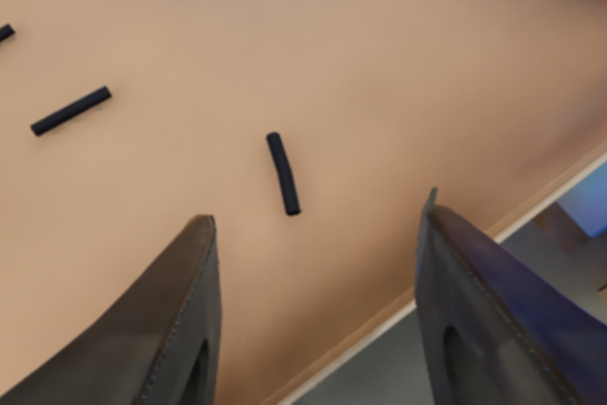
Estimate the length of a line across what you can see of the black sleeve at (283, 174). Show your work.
Real span ≈ 1.8 cm
Edge pixels: (272, 132), (295, 214)
Span in pixels = √((295 - 272)² + (214 - 132)²) = 85 px
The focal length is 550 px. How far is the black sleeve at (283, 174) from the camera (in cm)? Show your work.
Depth = focal length × real span / span in pixels = 550 × 1.8 / 85 = 11.6 cm
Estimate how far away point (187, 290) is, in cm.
6.3
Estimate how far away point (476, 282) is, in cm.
6.3
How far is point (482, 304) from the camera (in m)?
0.061
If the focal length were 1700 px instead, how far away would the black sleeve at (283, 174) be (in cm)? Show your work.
Depth = focal length × real span / span in pixels = 1700 × 1.8 / 85 = 36.0 cm
